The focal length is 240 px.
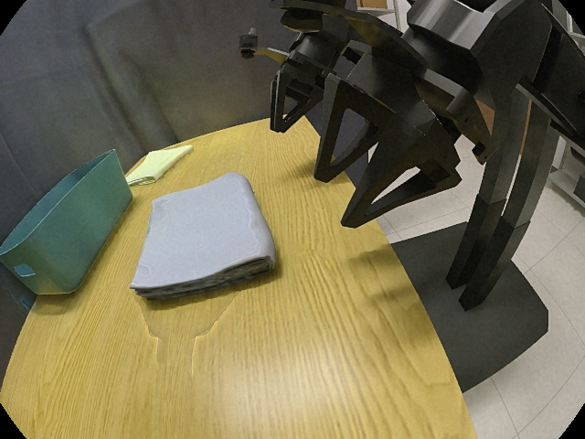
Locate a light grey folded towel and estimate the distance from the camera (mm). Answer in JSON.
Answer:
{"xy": [185, 241], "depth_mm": 246}

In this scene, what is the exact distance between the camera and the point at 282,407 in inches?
5.07

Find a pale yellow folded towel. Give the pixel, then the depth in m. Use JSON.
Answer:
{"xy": [138, 176], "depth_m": 0.509}

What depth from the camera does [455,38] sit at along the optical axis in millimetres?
69

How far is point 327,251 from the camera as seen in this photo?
239 mm

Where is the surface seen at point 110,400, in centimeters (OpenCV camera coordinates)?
(-16.9, 16.8, 12.8)

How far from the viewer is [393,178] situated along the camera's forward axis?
0.109 meters

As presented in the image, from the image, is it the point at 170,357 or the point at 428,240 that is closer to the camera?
the point at 170,357

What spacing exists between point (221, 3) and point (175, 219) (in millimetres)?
654

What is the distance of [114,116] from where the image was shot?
60.0cm

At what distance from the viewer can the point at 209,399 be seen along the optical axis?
0.449 ft

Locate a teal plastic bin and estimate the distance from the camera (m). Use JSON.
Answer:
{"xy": [64, 262], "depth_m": 0.222}

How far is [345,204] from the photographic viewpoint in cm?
29.6

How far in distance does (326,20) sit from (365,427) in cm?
42.2

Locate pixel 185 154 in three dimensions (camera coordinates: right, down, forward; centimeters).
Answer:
(-29.4, -17.9, 59.0)

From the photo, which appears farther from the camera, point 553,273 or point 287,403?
point 553,273

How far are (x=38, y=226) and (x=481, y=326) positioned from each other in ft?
3.346

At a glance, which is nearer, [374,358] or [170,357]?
[374,358]

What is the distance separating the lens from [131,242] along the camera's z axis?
31.8cm

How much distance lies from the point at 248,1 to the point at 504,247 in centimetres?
92.7
